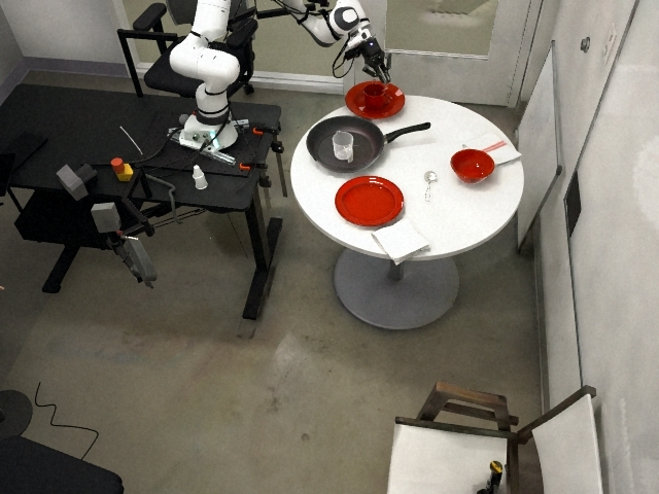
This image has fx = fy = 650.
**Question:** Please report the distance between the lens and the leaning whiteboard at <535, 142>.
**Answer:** Around 3.25 m.

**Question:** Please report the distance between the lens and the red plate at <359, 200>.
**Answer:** Around 2.45 m.

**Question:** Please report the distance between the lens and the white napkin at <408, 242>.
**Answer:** Around 2.29 m.

